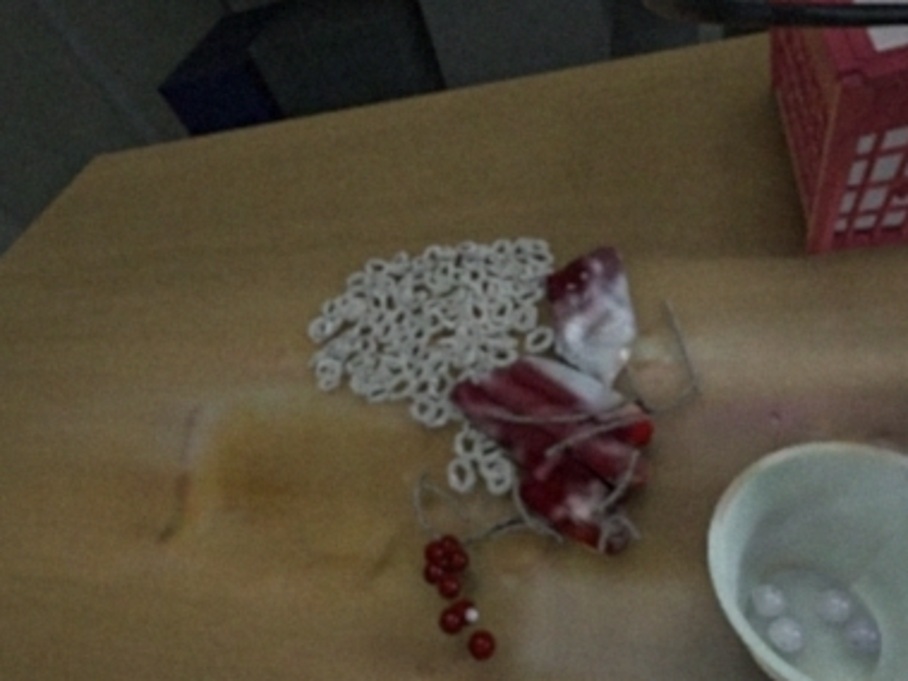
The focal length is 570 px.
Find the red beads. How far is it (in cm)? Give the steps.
Location: (437, 576)
Edges: (443, 534), (453, 635)
Span in pixels = sqrt((453 - 443)^2 + (635 - 534)^2) = 101 px
Actual span: about 4.2 cm
Distance from the camera = focal length * actual span / span in pixels = 570 * 4.2 / 101 = 23.7 cm
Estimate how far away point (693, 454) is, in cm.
25.9
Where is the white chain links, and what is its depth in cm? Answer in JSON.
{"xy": [401, 291], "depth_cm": 37.2}
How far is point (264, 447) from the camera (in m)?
0.33
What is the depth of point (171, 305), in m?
0.45
